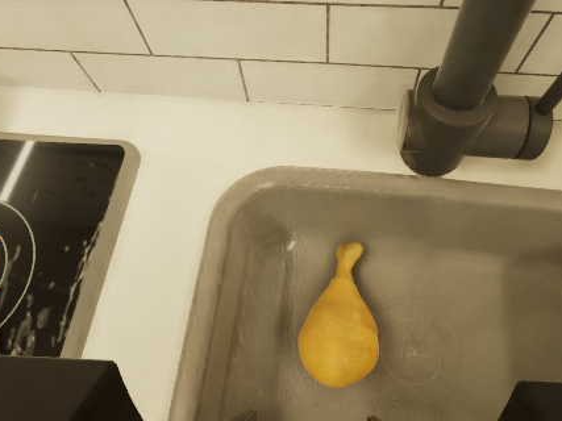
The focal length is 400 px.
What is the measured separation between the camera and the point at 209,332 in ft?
0.644

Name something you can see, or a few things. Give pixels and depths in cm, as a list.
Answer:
- chicken leg (336, 361): 21.5 cm
- tap spout (479, 57): 14.8 cm

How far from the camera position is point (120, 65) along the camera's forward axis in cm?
24.1

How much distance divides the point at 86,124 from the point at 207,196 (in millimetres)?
98

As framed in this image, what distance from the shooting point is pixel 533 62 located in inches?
7.70

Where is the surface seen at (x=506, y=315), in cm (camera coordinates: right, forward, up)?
(14.6, 25.3, -6.8)

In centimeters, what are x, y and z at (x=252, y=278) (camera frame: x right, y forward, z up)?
(-2.0, 27.4, -4.6)

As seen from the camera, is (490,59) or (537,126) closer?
(490,59)

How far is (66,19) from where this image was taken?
0.214 meters

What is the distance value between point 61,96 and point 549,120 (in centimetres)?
28.6

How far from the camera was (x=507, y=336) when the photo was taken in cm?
24.8

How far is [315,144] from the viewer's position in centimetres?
23.9

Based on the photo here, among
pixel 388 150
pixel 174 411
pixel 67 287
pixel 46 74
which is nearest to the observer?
pixel 174 411

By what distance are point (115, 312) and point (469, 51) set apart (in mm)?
202

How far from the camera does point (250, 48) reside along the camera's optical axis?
21.4 cm

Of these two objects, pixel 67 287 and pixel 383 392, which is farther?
pixel 383 392

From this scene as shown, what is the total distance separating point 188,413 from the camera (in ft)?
0.596

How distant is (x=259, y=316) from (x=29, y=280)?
0.436ft
